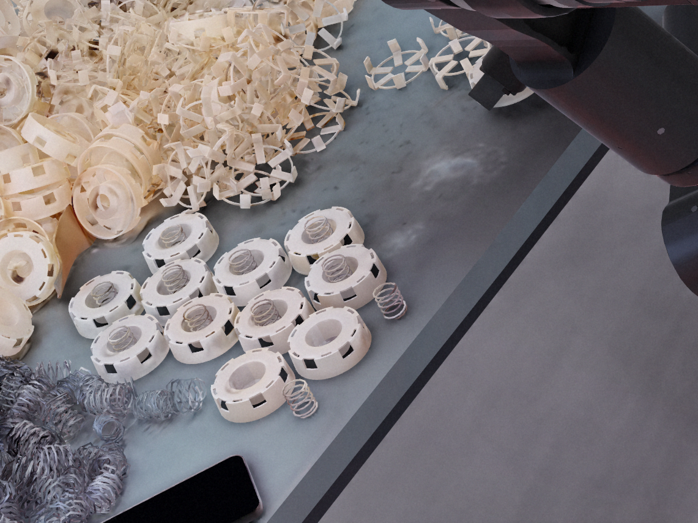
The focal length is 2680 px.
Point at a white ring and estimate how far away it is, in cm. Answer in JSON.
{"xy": [245, 383], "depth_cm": 214.7}
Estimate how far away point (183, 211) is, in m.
2.35
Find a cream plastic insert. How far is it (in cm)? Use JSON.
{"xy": [328, 60], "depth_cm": 242.0}
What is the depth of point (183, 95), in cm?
244.8
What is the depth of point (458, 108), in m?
2.35
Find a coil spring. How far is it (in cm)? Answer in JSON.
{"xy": [285, 396], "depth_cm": 207.8}
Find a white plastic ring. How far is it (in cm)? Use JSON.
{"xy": [324, 333], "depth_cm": 215.1}
